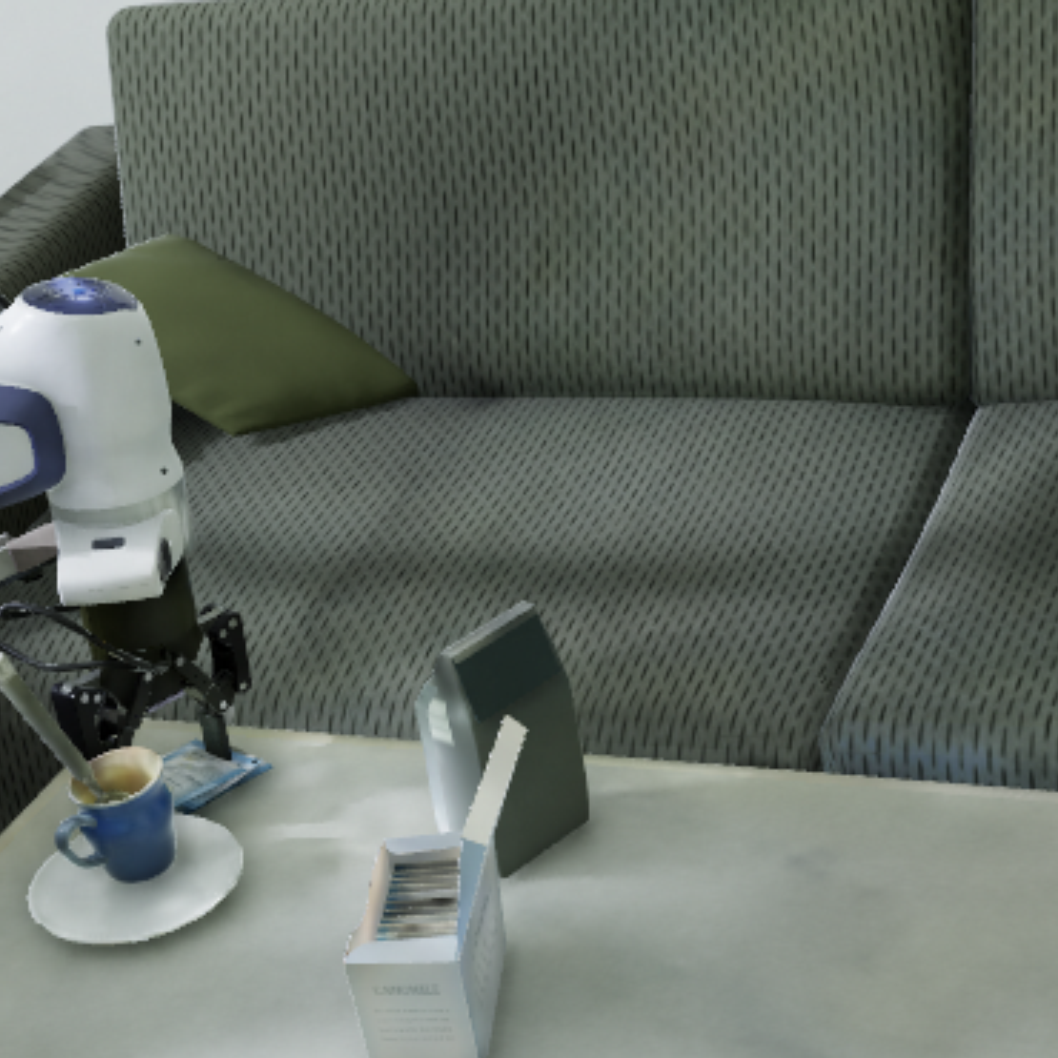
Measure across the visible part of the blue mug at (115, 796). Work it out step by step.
True size: about 8.5 cm
Edge pixels: (115, 749), (115, 879)
Size in the image = 879 - 749 = 130 px
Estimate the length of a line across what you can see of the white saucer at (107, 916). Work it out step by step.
True size: about 14.1 cm
Edge pixels: (31, 917), (242, 852)
Size in the image = sqrt((242 - 31)^2 + (917 - 852)^2) = 221 px
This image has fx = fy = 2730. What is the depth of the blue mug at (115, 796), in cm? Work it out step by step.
Depth = focal length * true size / size in the image = 2730 * 8.5 / 130 = 178.5 cm
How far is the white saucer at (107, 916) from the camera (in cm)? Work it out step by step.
Depth = focal length * true size / size in the image = 2730 * 14.1 / 221 = 174.2 cm
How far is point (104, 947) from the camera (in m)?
1.714
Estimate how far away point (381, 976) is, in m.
1.502
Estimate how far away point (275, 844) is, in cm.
178.5
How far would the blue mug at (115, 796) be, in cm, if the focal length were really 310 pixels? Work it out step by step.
Depth = focal length * true size / size in the image = 310 * 8.5 / 130 = 20.3 cm
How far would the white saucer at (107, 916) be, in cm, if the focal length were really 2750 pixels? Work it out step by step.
Depth = focal length * true size / size in the image = 2750 * 14.1 / 221 = 175.5 cm
